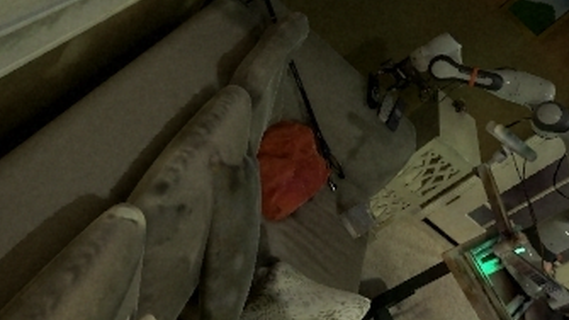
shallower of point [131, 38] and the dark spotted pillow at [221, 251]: the dark spotted pillow at [221, 251]
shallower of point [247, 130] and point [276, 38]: point [247, 130]
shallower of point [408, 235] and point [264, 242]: point [264, 242]
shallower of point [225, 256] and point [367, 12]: point [225, 256]
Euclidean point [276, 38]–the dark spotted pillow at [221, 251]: 0.7 meters
